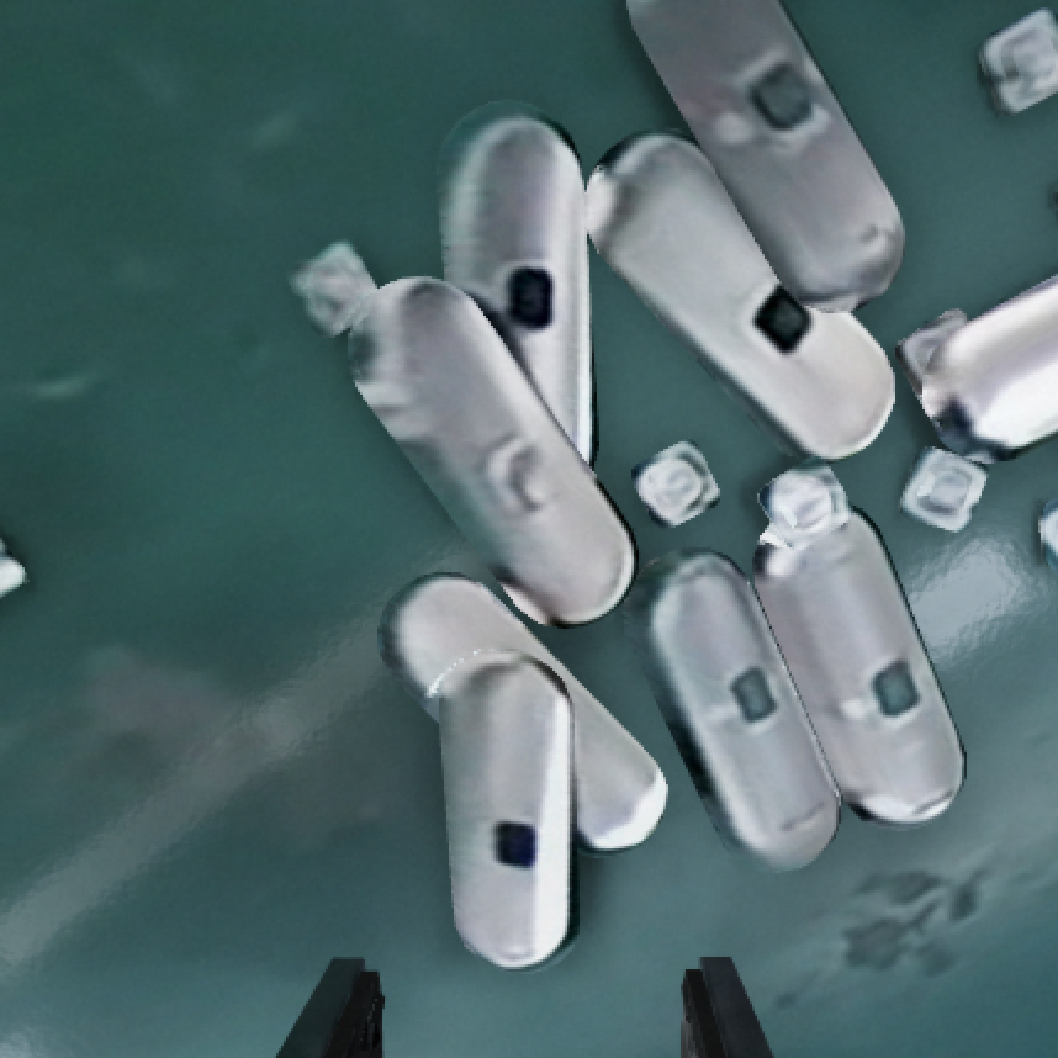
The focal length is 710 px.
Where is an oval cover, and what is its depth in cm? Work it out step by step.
Pixel: (499, 896)
Opposite edges: (446, 814), (576, 810)
Span in pixels = √((576 - 446)² + (814 - 810)²) = 130 px
Actual span ≈ 2.0 cm
Depth = focal length × actual span / span in pixels = 710 × 2.0 / 130 = 10.9 cm
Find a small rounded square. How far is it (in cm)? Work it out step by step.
Pixel: (945, 494)
Opposite edges: (931, 524), (955, 453)
Span in pixels = √((955 - 931)² + (524 - 453)²) = 75 px
Actual span ≈ 1.0 cm
Depth = focal length × actual span / span in pixels = 710 × 1.0 / 75 = 9.5 cm
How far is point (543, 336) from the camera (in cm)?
9.7
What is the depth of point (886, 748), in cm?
10.6
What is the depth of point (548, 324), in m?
0.097
